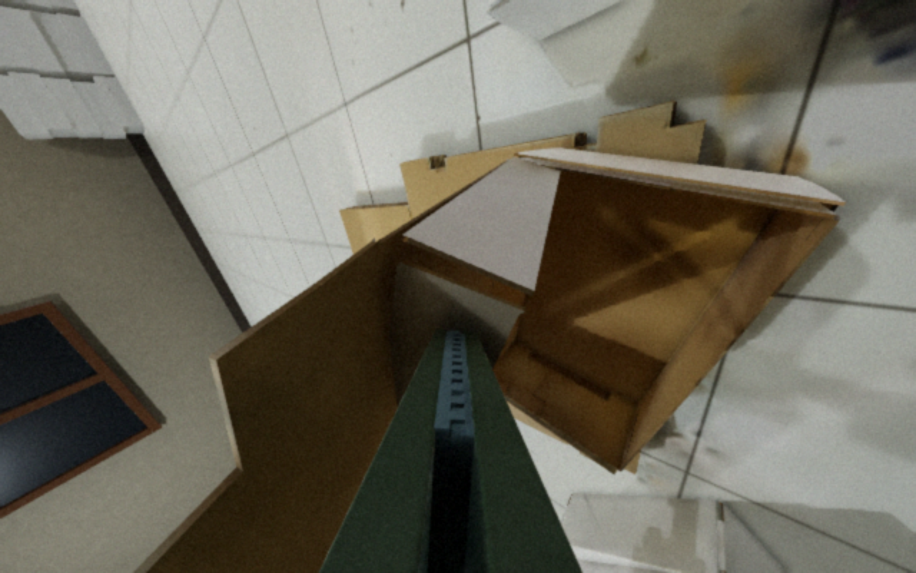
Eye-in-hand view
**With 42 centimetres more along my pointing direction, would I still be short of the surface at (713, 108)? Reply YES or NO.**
NO.

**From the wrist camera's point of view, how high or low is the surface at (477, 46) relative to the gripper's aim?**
It's 29.9 centimetres up.

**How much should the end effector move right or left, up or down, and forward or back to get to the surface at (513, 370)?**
That's 8.4 centimetres to the right, 13.1 centimetres down and 29.8 centimetres forward.

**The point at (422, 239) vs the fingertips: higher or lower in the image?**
In the image, the point at (422, 239) appears higher than the fingertips.

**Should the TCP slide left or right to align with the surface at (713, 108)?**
I'm going with right.

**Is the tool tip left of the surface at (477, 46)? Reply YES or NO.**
YES.

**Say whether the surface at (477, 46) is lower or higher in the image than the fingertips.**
The surface at (477, 46) is higher in the image.

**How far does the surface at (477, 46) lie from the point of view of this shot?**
Close to 33.8 centimetres.

